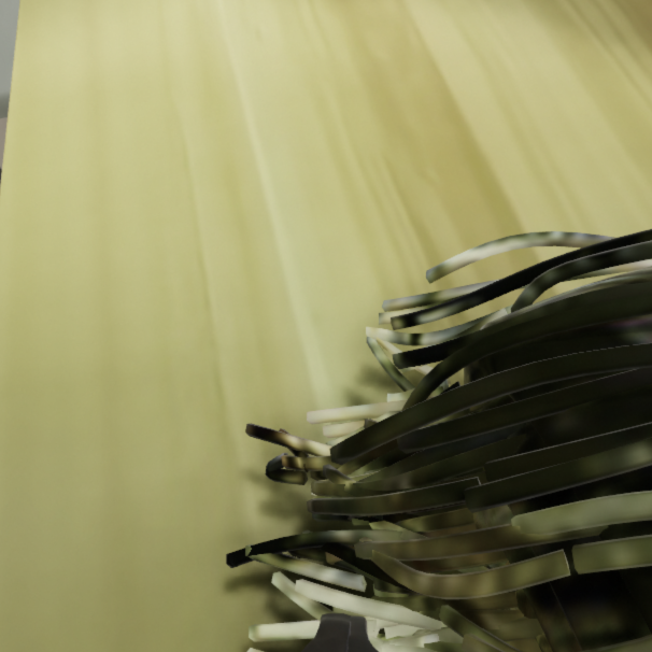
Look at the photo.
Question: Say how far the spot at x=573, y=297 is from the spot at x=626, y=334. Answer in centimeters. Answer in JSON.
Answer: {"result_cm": 1.1}

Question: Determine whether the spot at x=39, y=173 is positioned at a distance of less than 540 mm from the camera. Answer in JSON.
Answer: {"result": true}

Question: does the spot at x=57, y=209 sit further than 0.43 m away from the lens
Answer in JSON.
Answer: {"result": false}

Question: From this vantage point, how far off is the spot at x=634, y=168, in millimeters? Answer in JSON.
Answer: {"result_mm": 235}

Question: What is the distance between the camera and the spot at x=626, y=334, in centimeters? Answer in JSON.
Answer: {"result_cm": 9.5}

